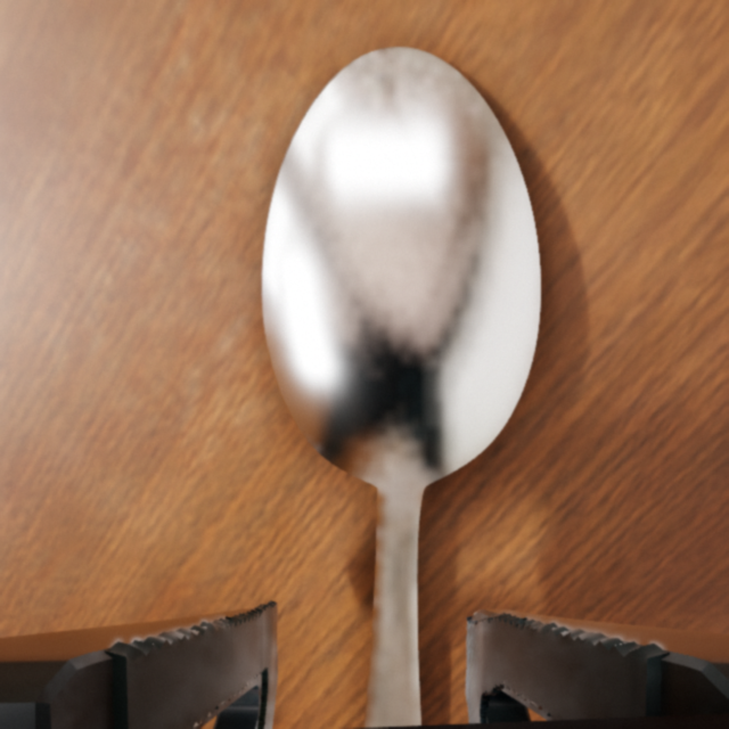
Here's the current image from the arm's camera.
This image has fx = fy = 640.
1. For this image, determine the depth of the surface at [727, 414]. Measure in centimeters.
around 11.5 cm
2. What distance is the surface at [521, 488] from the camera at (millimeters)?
around 121 mm
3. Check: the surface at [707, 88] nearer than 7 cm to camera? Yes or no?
no
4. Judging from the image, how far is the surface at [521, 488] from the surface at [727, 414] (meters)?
around 0.039 m
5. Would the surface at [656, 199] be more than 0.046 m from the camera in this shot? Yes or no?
yes
